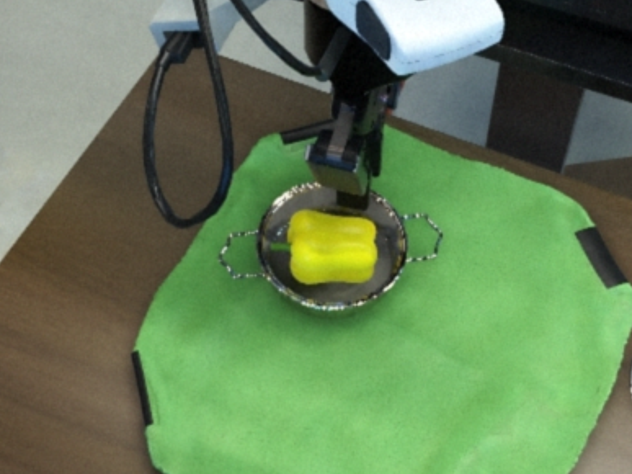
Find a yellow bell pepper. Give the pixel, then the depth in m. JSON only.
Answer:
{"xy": [337, 259], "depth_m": 0.701}

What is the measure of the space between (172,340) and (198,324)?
0.063ft

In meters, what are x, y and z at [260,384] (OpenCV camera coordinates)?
(-0.033, 0.091, 0.695)

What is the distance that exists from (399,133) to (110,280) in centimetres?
22.9

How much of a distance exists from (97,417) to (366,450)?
0.164 m

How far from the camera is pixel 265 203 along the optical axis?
2.521ft

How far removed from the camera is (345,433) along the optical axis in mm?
675

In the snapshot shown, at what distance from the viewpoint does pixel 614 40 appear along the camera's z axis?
80.3 centimetres

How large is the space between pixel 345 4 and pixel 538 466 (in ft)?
0.977

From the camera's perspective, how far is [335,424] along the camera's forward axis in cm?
67.8

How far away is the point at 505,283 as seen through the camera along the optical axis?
732 mm

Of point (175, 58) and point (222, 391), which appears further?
point (222, 391)

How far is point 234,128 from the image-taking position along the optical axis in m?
0.811

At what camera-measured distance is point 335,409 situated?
2.241 feet

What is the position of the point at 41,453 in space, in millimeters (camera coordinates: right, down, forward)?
(-160, 127, 677)

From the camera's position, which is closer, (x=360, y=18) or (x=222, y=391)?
(x=360, y=18)

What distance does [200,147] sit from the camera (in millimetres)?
801
